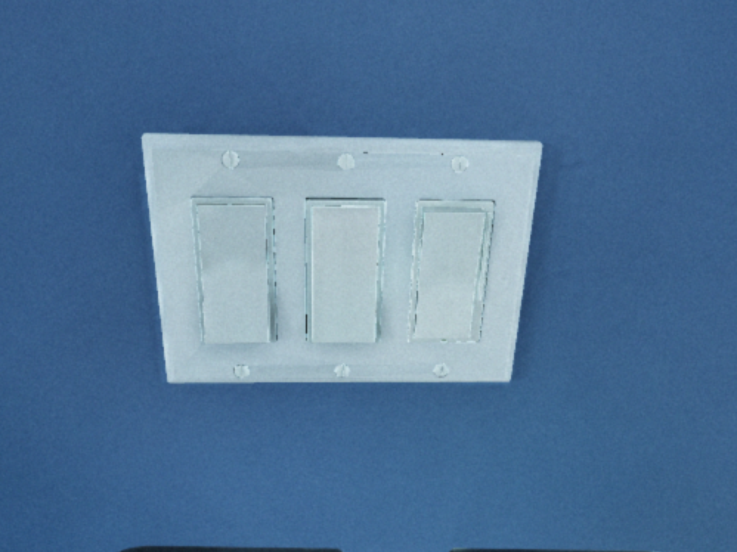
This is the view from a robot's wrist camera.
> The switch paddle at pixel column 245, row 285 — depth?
approximately 26.2 cm
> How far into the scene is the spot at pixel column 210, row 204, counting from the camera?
approximately 24.8 cm
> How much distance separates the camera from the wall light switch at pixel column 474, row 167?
approximately 25.1 cm
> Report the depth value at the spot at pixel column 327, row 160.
approximately 24.7 cm
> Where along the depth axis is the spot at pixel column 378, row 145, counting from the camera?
approximately 24.7 cm
